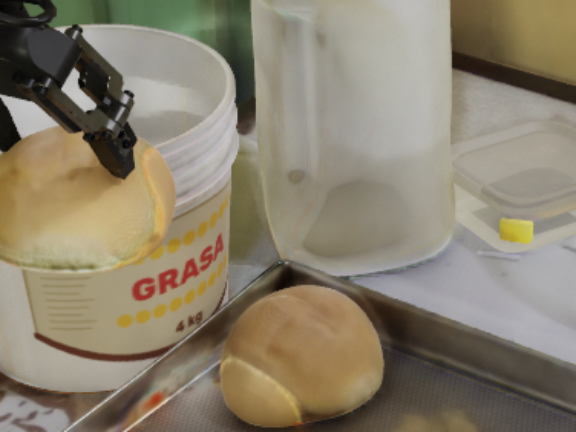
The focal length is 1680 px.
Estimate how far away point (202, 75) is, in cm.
118.5
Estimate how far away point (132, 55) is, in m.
1.218
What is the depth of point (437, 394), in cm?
113.0
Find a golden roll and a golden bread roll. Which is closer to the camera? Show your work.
Golden roll: at (320, 354), depth ~ 109.7 cm
Golden bread roll: at (63, 199), depth ~ 92.0 cm
Depths: 92.0 < 109.7
Answer: golden bread roll
